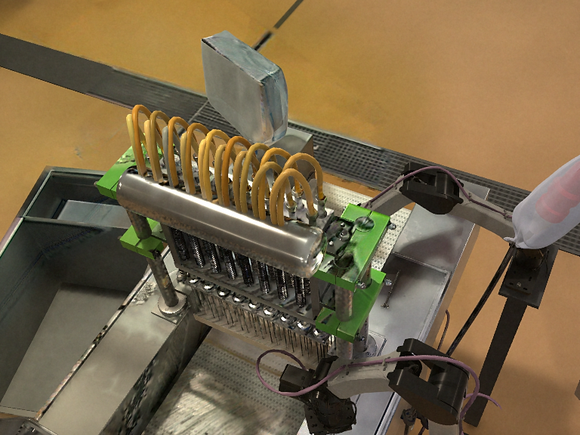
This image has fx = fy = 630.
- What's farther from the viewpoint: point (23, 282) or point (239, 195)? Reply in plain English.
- point (23, 282)
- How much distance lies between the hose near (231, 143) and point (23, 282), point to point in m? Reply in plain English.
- Close to 1.83 m.
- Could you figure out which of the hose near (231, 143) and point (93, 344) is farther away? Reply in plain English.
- It's point (93, 344).
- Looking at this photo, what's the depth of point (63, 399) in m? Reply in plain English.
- Roughly 1.53 m from the viewpoint.
